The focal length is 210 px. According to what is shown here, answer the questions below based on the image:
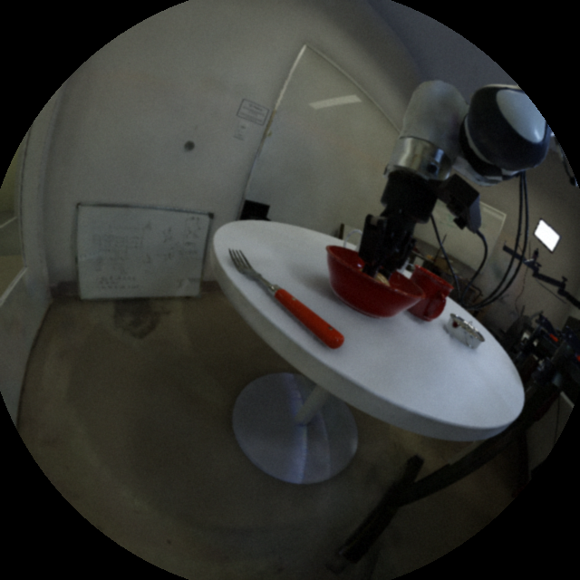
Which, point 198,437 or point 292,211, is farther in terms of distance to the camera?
point 292,211

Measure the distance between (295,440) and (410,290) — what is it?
30.19 inches

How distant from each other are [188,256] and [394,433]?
5.369ft

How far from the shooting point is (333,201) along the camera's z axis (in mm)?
1766

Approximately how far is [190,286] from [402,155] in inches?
56.52

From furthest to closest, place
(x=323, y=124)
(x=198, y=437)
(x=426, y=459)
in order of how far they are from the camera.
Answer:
(x=323, y=124) → (x=426, y=459) → (x=198, y=437)

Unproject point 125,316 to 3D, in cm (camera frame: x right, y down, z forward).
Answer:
(-97.4, 15.8, 98.2)

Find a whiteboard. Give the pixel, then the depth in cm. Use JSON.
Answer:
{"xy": [156, 246], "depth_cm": 109.9}

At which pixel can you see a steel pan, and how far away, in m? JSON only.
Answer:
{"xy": [453, 326], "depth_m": 0.321}

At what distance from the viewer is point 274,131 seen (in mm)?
1132

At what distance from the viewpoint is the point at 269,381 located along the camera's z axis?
98.7cm

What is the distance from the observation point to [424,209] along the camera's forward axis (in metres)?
0.213

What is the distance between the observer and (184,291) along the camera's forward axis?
134.5 cm

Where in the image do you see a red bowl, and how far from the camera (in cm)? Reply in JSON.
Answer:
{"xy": [362, 301], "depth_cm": 24.8}

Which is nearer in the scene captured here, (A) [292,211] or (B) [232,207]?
(B) [232,207]

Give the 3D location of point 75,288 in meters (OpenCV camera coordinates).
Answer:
(-1.386, -0.009, 0.865)

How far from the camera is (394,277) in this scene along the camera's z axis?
0.337 metres

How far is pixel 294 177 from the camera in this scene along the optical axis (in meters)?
1.418

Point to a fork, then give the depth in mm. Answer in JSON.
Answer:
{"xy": [329, 338], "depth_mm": 175}

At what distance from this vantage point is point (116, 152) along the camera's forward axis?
68.7cm

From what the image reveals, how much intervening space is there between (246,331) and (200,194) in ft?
2.989
